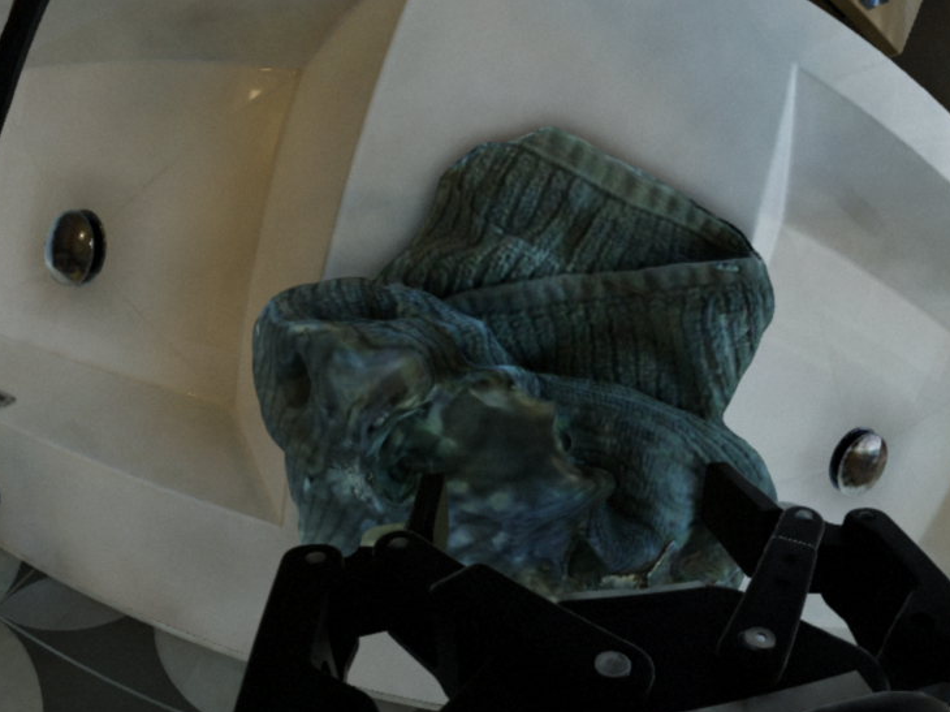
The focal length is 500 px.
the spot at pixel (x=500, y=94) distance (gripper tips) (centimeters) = 16.8
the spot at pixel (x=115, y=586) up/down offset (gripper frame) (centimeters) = 13.3 down
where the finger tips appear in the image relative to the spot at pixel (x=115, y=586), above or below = above
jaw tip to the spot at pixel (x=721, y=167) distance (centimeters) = 16.7
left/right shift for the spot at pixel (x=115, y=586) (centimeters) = 29.6 to the left
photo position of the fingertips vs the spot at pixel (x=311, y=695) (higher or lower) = higher
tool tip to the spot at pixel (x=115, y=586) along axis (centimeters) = 7.6
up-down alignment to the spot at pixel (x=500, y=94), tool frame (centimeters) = 14.7 up
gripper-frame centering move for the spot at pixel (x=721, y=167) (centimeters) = 8.5 to the right, then 12.1 up
